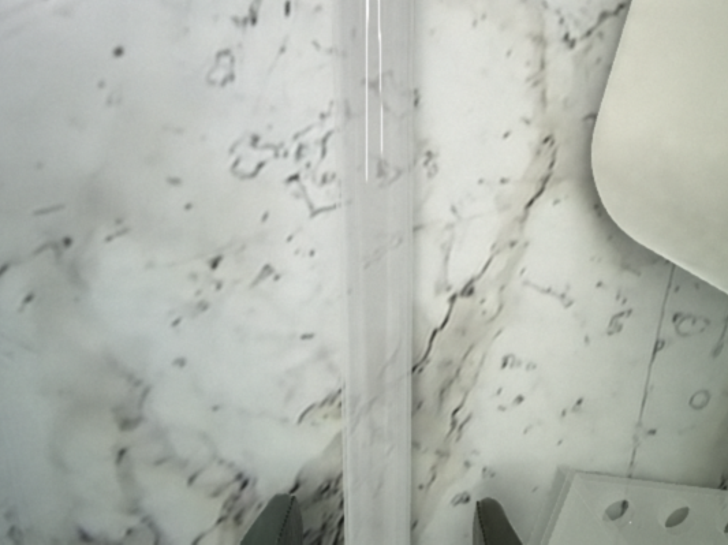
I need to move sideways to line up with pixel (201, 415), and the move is 4 centimetres left.
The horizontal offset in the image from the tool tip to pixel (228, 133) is 3 centimetres left.
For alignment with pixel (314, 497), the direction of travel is left.
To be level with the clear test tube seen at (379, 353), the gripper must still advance 1 centimetre.
